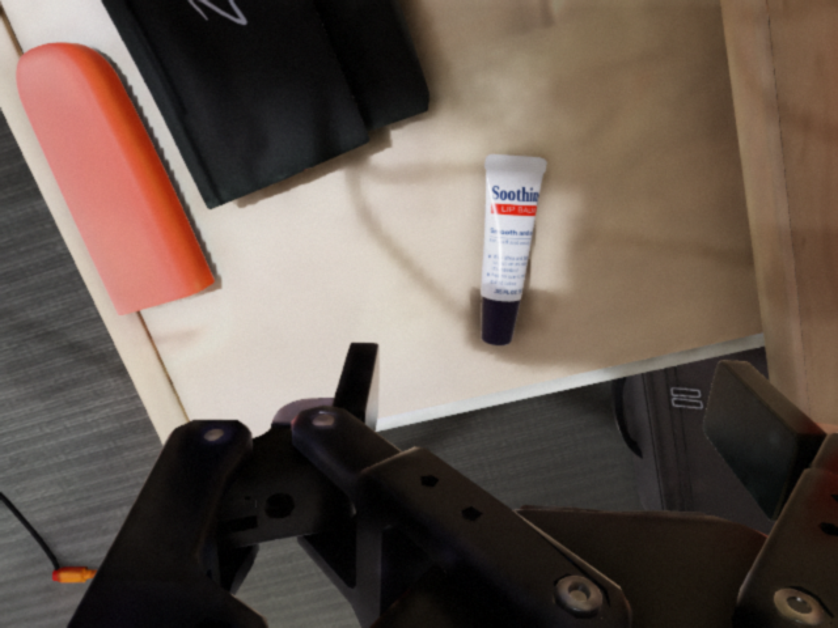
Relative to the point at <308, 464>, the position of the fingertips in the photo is higher.
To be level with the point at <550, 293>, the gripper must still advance 11.9 centimeters.
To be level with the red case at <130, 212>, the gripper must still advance 10.1 centimeters.
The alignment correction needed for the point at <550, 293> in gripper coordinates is 2.7 centimeters to the right and 1.9 centimeters down.
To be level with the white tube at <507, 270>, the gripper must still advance 10.3 centimeters.
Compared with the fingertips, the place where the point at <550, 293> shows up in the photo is higher.
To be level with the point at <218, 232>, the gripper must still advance 12.0 centimeters.
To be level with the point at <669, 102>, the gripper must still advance 12.0 centimeters.
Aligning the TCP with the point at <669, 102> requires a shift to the right.
